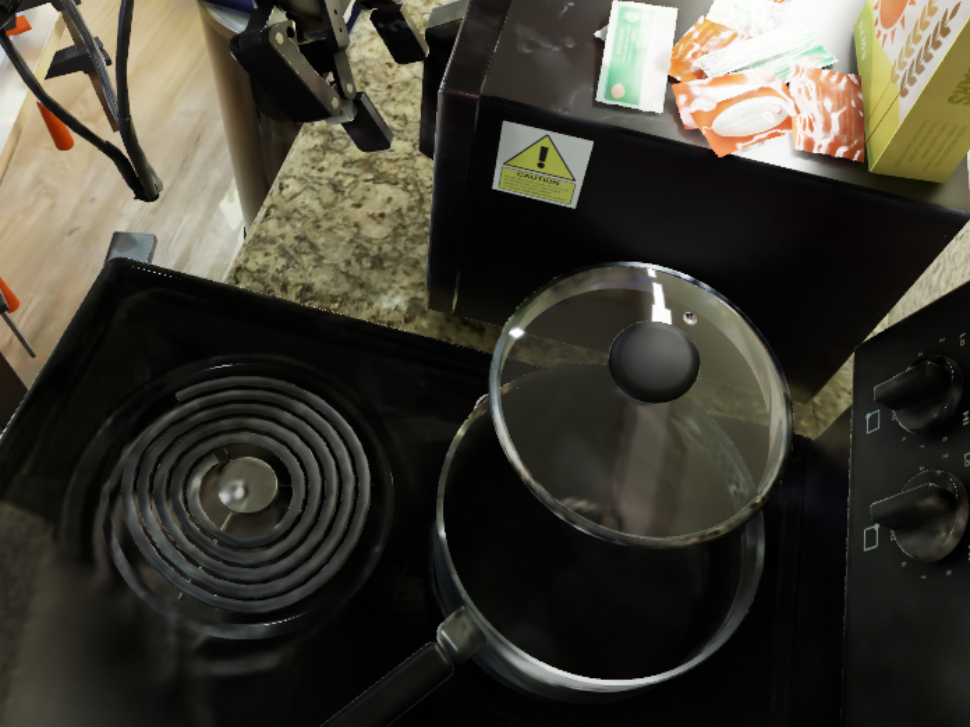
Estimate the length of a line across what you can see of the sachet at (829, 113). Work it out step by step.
Actual size ~ 4.2 cm
Edge pixels: (801, 113), (863, 113)
Apparent size = 863 - 801 = 62 px
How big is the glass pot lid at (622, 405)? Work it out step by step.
Actual size ~ 20.4 cm
Edge pixels: (489, 405), (793, 405)
Apparent size = 793 - 489 = 304 px
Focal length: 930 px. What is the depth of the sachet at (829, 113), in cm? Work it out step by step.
Depth = focal length * actual size / apparent size = 930 * 4.2 / 62 = 63.0 cm
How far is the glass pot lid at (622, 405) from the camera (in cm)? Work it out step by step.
Depth = focal length * actual size / apparent size = 930 * 20.4 / 304 = 62.4 cm
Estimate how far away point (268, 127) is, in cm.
143.6
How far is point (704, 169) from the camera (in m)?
0.584
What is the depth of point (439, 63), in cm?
70.6
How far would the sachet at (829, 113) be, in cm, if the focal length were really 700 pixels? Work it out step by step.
Depth = focal length * actual size / apparent size = 700 * 4.2 / 62 = 47.4 cm
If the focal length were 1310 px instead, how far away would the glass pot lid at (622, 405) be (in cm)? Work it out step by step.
Depth = focal length * actual size / apparent size = 1310 * 20.4 / 304 = 87.9 cm
